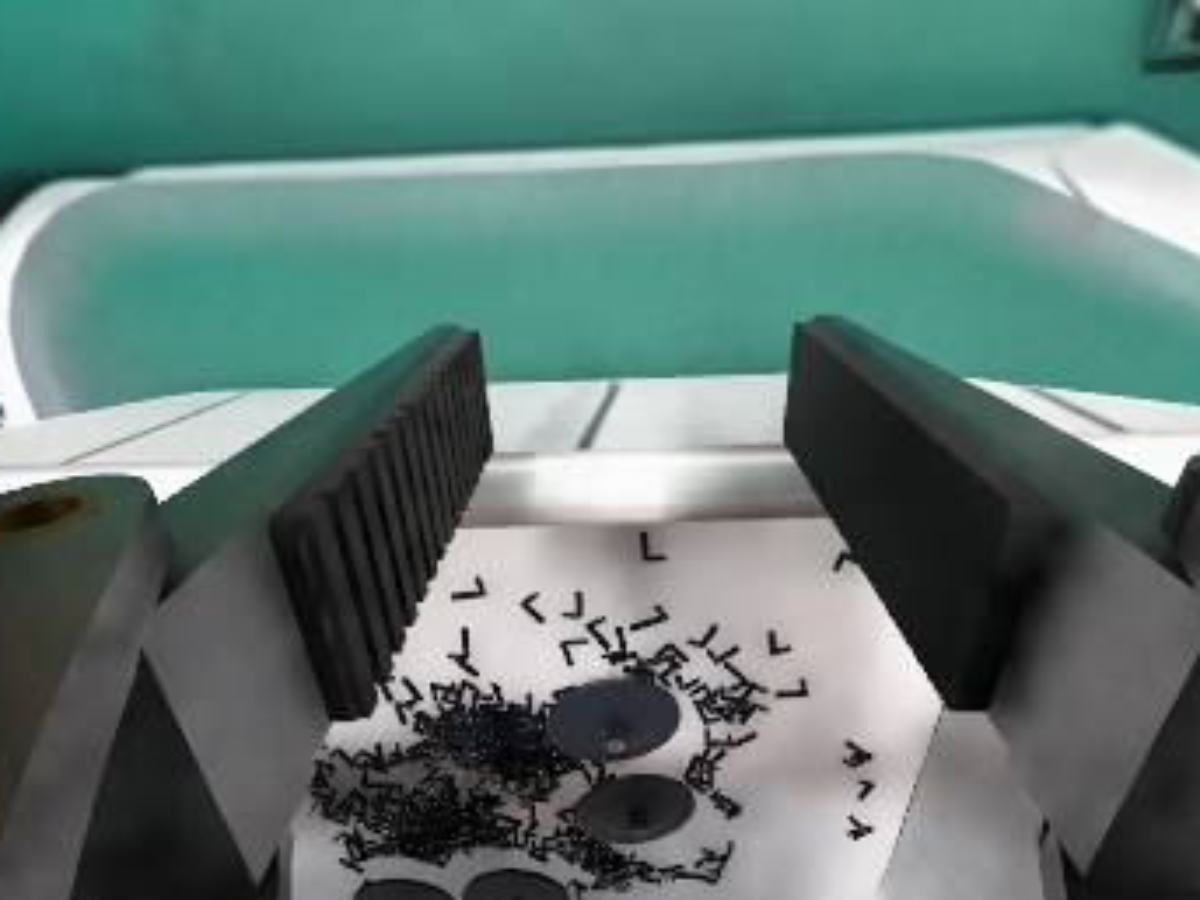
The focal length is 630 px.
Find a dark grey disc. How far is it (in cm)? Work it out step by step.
Pixel: (645, 807)
Edge pixels: (577, 808), (695, 808)
Size in pixels = 695 - 577 = 118 px
Actual size: about 6.3 cm
Depth = focal length * actual size / size in pixels = 630 * 6.3 / 118 = 33.6 cm
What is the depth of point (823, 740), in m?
0.311
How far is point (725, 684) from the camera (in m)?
0.292
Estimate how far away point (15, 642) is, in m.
0.025
